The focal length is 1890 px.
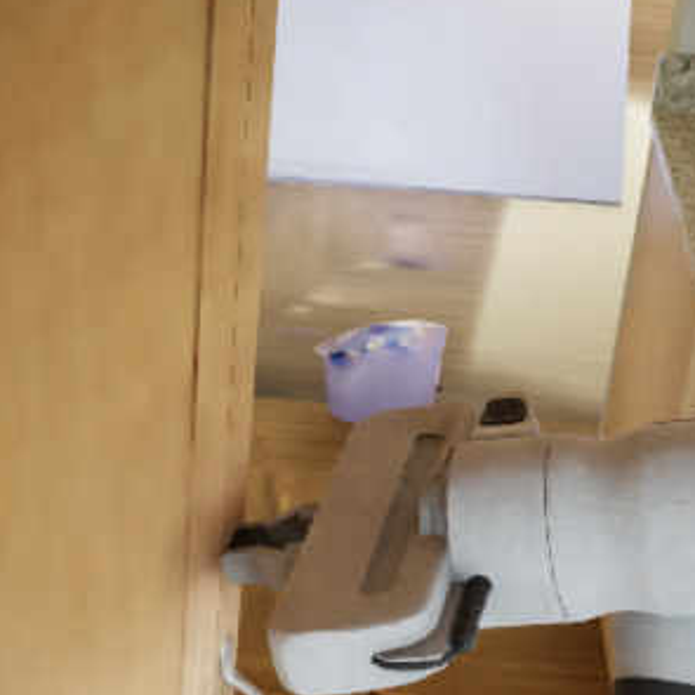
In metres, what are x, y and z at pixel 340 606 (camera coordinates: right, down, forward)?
(-0.003, 0.115, 0.831)

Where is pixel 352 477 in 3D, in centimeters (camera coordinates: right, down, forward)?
(0.2, 6.4, 93.4)

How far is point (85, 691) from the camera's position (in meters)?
0.832

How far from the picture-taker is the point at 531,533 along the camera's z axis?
842mm

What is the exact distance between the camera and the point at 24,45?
63.5 cm

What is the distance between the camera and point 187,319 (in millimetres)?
835

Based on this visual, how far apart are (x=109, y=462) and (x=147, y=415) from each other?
3.5 centimetres

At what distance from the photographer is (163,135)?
2.498 feet

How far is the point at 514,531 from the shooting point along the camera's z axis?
84.5cm

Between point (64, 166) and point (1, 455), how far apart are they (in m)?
0.109

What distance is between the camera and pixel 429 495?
87.8 cm

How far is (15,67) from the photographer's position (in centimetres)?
63.3

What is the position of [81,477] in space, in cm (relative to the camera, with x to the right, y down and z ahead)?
(-10.9, 5.3, 76.8)

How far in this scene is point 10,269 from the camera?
0.665 metres
